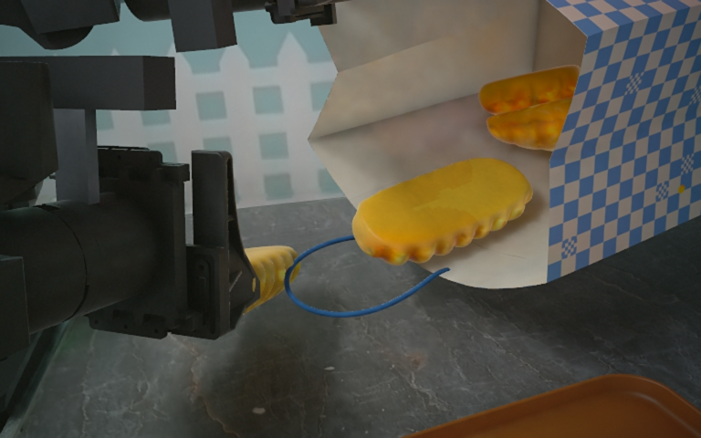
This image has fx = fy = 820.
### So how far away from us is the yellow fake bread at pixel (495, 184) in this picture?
About 23.4 inches

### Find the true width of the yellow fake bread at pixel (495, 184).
About 2.4 inches

